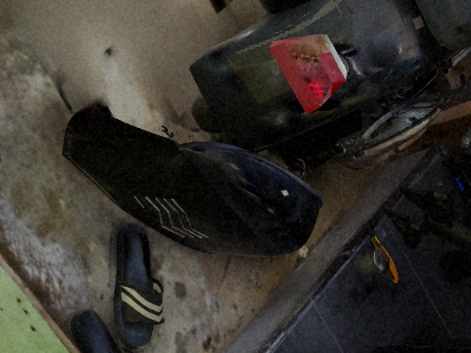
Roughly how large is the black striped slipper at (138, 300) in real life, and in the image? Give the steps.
Real size ≈ 28.1 cm
Endpoints: (135, 223), (140, 349)
Size in pixels = √((140 - 135)² + (349 - 223)²) = 126 px
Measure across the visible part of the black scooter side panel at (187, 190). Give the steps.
Real size ≈ 55.8 cm
Endpoints: (63, 155), (314, 226)
Size in pixels = √((314 - 63)² + (226 - 155)²) = 261 px
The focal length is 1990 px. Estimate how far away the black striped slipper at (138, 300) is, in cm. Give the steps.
Distance from the camera = focal length · real size / size in pixels = 1990 · 28.1 / 126 = 443.8 cm
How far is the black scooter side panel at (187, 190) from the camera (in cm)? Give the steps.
Distance from the camera = focal length · real size / size in pixels = 1990 · 55.8 / 261 = 425.4 cm
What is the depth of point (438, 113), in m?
4.457
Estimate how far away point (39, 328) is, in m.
3.866
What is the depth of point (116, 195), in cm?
423.4
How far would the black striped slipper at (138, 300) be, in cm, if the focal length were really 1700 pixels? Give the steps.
Distance from the camera = focal length · real size / size in pixels = 1700 · 28.1 / 126 = 379.1 cm
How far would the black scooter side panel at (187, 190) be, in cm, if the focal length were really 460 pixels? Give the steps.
Distance from the camera = focal length · real size / size in pixels = 460 · 55.8 / 261 = 98.3 cm
